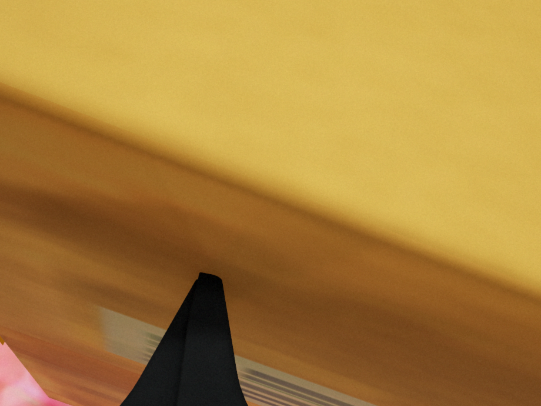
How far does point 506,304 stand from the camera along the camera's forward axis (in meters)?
0.084

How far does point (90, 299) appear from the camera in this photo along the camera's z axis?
146 millimetres

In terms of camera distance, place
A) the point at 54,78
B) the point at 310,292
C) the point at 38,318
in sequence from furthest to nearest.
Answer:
the point at 38,318
the point at 310,292
the point at 54,78

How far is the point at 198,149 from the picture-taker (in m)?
0.075

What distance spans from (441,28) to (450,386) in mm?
72

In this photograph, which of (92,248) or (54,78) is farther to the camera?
(92,248)

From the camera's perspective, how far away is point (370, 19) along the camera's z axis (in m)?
0.092

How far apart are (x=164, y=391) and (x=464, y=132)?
2.21 inches

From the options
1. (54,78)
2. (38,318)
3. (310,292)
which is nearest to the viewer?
(54,78)

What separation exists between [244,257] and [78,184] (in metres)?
0.028

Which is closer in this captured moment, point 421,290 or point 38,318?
point 421,290

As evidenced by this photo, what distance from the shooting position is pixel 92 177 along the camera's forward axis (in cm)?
8.7

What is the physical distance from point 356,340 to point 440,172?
46 millimetres

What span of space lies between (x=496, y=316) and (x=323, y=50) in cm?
4.7

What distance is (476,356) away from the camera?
0.104m

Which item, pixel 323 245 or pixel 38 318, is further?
pixel 38 318

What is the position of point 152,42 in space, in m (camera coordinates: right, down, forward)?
(-0.016, -0.022, 0.081)

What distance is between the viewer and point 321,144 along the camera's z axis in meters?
0.080

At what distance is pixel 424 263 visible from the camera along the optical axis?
0.080 m

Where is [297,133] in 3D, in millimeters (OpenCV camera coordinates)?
(4, -9, 80)

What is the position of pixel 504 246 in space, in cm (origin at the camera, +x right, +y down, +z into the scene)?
(3.1, 0.6, 7.9)

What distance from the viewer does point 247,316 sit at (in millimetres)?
122
